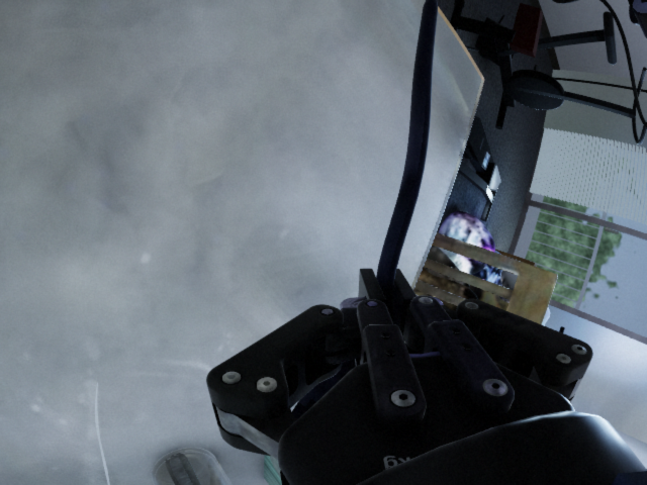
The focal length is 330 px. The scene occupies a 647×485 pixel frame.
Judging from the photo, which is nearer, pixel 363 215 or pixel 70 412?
pixel 70 412

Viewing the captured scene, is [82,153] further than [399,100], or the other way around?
[399,100]

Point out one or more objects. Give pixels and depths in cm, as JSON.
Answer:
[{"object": "wooden chair", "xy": [530, 277], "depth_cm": 64.7}]

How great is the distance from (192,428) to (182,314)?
13.6 cm

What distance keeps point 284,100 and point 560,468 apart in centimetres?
26.8

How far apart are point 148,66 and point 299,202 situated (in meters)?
0.168

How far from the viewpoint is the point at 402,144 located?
1.143ft

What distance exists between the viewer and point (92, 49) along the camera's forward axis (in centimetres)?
14.4

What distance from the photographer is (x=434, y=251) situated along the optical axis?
1.058 metres

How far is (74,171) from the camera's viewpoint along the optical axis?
16.2 cm

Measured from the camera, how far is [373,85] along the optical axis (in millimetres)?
297

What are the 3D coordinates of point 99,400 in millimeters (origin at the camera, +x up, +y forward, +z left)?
(-133, 205, 188)

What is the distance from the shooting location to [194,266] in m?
0.237

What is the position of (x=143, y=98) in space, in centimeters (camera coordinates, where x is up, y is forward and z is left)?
(9.5, 17.8, 11.9)

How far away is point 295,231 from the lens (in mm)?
290

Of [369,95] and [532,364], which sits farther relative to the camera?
[369,95]

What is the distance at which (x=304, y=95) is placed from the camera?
25.5 centimetres
